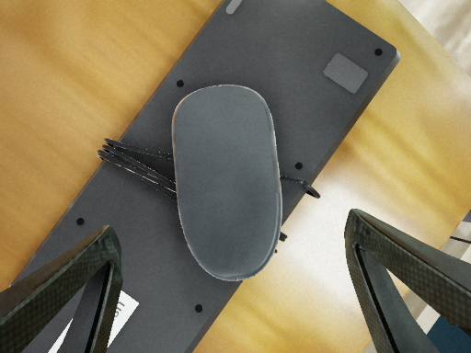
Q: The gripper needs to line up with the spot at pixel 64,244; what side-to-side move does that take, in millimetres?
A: 110 mm to the left
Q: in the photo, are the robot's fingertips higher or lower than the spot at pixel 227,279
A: higher
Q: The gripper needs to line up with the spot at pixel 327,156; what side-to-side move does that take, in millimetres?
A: 70 mm to the right
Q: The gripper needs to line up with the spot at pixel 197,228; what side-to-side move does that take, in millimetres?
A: 17 mm to the left
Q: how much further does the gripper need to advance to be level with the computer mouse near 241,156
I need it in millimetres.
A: 53 mm
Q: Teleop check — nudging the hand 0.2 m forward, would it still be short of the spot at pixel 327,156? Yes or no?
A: no
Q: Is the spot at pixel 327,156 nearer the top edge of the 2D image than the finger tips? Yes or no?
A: yes
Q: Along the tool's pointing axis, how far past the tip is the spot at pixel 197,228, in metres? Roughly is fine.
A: 0.03 m
